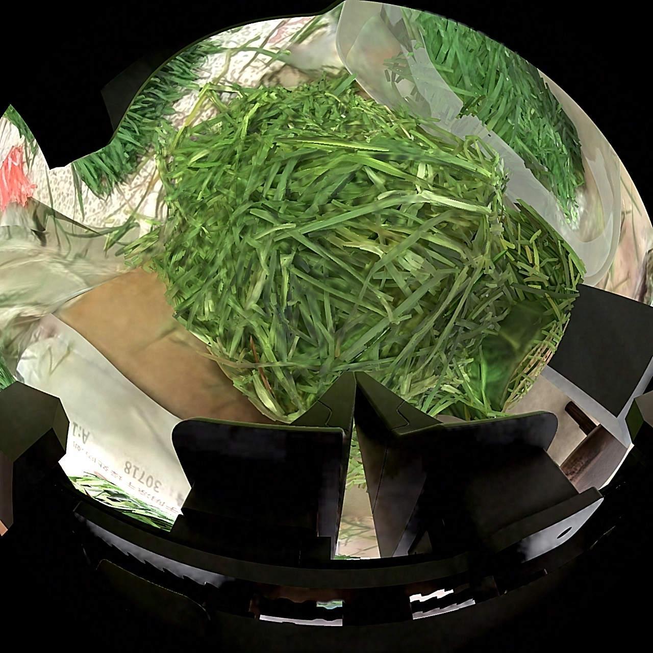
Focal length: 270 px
Distance of the spot at pixel (x=141, y=344) from the lens? Tell me briefly.
Close to 0.262 metres.
What distance separates the spot at pixel (x=334, y=606) from the camera? Tell me briefly.
Around 0.687 metres.
Tell me the distance from the camera to the spot at pixel (x=227, y=254). Tell me briefly.
0.233 metres, roughly.
Where along the depth axis is the spot at pixel (x=33, y=265), counting from the camera? Tell me briefly.
About 0.223 metres.
Give the 3D distance separating the spot at pixel (x=141, y=344) and the spot at pixel (x=441, y=241). Tell me briefly.
Best guess: 0.327 metres.
From this vantage point, how far off is the spot at pixel (x=425, y=374)? Tell me briefly.
Close to 0.254 metres.
